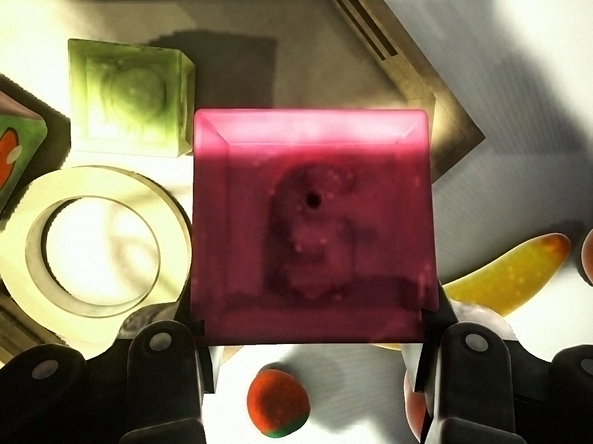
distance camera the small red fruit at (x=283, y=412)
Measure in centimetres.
Depth: 29 cm.
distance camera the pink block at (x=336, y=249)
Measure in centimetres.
Depth: 10 cm.
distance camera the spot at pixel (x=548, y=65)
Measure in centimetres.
Depth: 30 cm.
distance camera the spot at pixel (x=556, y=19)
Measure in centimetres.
Depth: 29 cm.
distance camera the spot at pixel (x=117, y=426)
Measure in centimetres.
Depth: 8 cm.
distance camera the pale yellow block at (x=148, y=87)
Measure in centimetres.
Depth: 22 cm.
